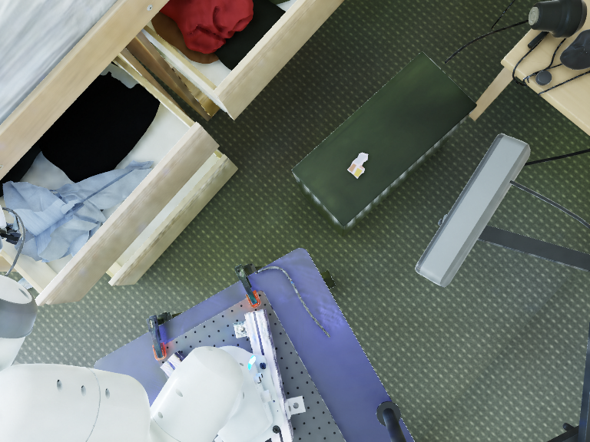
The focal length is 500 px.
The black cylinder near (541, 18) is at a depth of 1.1 metres.
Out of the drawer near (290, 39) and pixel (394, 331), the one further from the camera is pixel (394, 331).
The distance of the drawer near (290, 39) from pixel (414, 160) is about 0.5 metres.
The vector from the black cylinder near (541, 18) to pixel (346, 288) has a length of 1.1 metres.
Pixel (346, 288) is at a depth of 1.9 metres.
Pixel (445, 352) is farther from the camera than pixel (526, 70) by 0.7 metres.
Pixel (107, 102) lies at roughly 1.4 metres from the camera.
